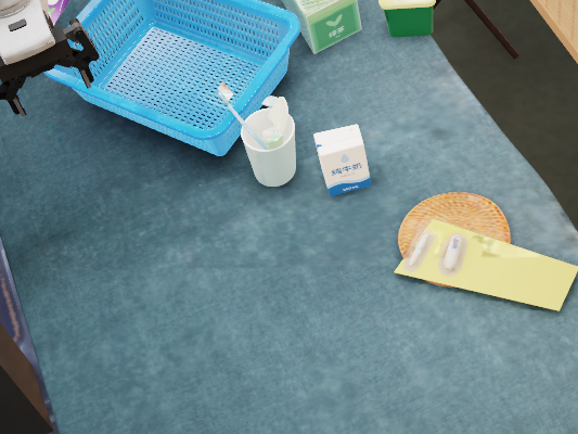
[INFO] the blue toothbrush at 226,91 depth value: 1.70 meters.
[INFO] spatial distance the blue toothbrush at 226,91 to the spot at 38,258: 0.39 meters.
[INFO] the yellow card at 467,254 distance to camera: 1.67 meters.
[INFO] the spot at 69,269 distance to camera: 1.78 meters.
[INFO] distance camera to the spot at 155,66: 1.98 meters.
[INFO] distance from the yellow card at 467,254 to the round woven placemat at 489,221: 0.06 meters.
[INFO] the round woven placemat at 489,221 camera range: 1.70 meters.
[INFO] estimated depth of the spot at 181,432: 1.61 meters.
